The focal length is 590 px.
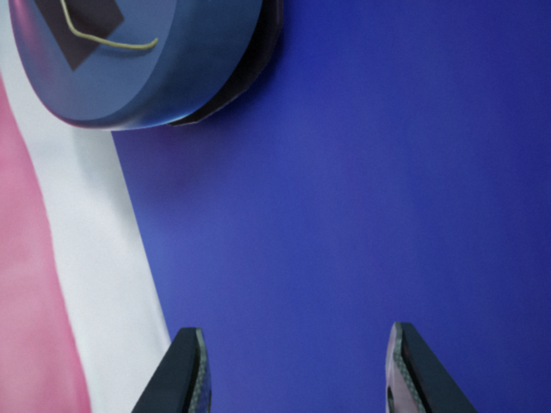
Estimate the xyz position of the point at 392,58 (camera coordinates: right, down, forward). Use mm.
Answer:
(39, -50, 201)

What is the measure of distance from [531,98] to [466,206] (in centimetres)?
3.9

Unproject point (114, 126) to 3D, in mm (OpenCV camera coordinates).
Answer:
(-62, -31, 227)

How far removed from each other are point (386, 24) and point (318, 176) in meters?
0.061

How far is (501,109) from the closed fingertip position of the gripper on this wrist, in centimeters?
10.6

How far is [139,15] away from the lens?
196mm

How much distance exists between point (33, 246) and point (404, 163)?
0.623ft

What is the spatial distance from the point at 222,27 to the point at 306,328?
123 millimetres

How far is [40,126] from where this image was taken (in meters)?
0.324

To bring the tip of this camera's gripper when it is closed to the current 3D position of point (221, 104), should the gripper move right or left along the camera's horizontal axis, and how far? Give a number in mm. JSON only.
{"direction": "left", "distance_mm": 27}

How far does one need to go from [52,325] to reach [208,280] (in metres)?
0.084

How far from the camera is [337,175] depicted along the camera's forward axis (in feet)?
0.732

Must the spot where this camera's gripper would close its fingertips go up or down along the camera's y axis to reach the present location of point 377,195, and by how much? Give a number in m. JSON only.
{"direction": "up", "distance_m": 0.034}

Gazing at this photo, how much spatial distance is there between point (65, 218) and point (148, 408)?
23.8 centimetres

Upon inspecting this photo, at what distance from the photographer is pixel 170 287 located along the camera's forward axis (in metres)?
0.302

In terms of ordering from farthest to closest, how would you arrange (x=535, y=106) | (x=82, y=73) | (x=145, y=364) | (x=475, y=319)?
(x=145, y=364), (x=82, y=73), (x=475, y=319), (x=535, y=106)

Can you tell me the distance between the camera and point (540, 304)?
7.11 inches

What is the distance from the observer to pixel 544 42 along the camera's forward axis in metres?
0.169

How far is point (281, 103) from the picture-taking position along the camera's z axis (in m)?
0.236

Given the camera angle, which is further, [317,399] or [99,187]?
[99,187]

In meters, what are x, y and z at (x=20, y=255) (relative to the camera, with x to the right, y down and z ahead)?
(-0.124, 0.024, 0.290)

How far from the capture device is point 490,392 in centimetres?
19.6

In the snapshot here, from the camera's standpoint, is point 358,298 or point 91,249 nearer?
point 358,298

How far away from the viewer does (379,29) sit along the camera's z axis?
0.203 metres

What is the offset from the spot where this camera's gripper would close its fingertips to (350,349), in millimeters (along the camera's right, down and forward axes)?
(24, 26, 112)

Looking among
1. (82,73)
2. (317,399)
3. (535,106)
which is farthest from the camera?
(317,399)
